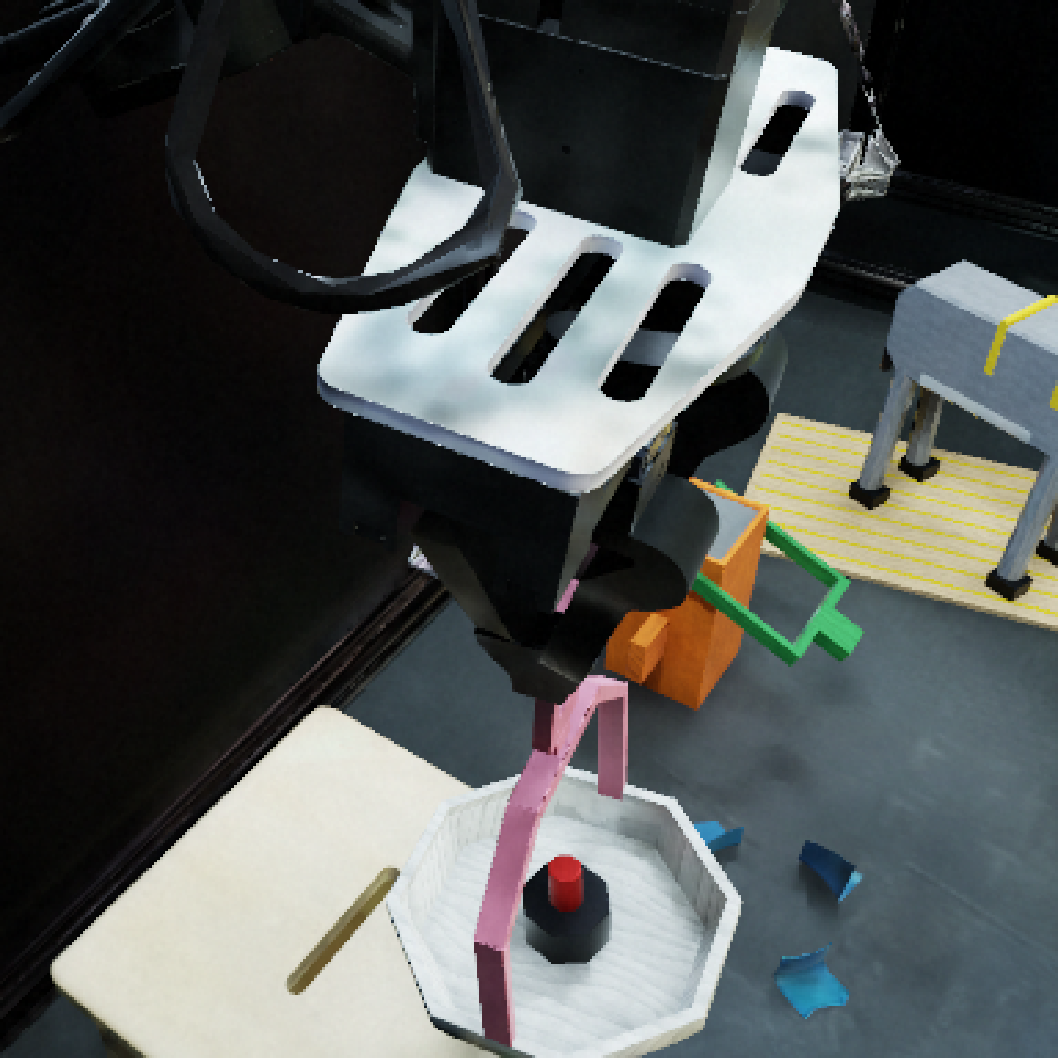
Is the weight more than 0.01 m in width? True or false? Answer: True.
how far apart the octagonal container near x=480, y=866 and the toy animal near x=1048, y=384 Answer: About 0.438 m.
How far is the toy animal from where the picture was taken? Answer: That's 0.640 m.
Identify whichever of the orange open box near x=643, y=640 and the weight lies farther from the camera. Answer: I think the orange open box.
